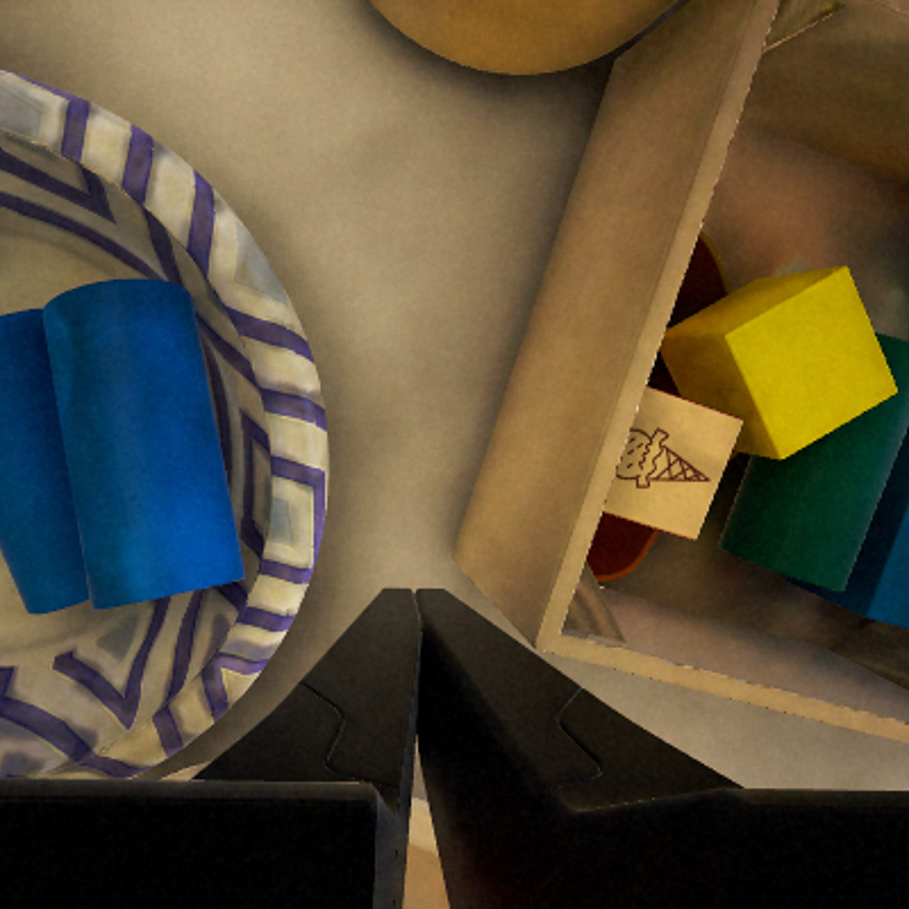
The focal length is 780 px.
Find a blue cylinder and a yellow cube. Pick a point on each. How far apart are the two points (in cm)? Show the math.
Blue cylinder: at (137, 491), depth ≈ 13.9 cm
Yellow cube: at (830, 355), depth ≈ 15.7 cm
Gap across the image ≈ 13.8 cm
Depth gap = 15.7 - 13.9 = 1.8 cm
Distance = √(gap across the image² + depth gap²) = √(13.8² + 1.8²) = 13.9 cm
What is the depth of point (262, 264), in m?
0.153
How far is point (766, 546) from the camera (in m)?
0.184
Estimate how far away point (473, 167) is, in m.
0.190
